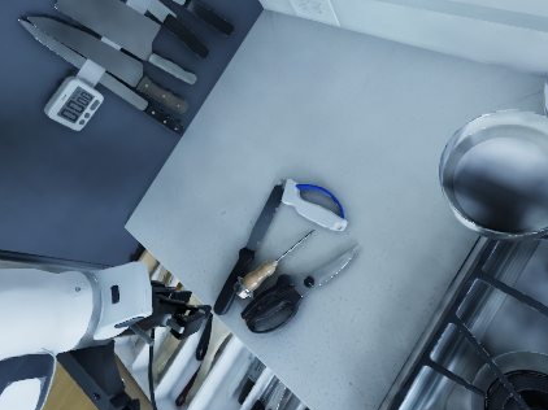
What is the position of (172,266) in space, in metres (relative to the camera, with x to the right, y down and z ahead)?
(-0.213, 0.129, 0.770)

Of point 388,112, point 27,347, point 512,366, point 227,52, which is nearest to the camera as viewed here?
point 27,347

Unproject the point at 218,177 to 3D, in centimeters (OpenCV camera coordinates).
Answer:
(-11.8, -6.1, 77.7)

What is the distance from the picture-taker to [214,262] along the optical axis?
722 millimetres

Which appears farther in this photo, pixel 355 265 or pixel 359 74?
pixel 359 74

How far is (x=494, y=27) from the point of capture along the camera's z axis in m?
0.49

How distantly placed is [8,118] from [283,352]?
0.60 m

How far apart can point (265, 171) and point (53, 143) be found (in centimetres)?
39.5

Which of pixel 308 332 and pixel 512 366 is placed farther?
pixel 308 332

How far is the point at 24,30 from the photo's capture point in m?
0.56

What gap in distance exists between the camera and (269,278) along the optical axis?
65.8 centimetres

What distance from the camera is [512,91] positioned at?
0.55 meters

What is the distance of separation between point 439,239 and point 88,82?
2.142 feet

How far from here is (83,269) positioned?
0.85m

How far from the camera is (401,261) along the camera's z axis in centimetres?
55.9

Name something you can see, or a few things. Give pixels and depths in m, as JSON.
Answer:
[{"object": "cleaver", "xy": [131, 36], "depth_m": 0.658}, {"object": "knife", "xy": [113, 60], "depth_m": 0.655}]

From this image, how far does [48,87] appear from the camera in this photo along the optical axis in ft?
2.04

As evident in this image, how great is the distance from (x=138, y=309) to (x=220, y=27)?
622mm
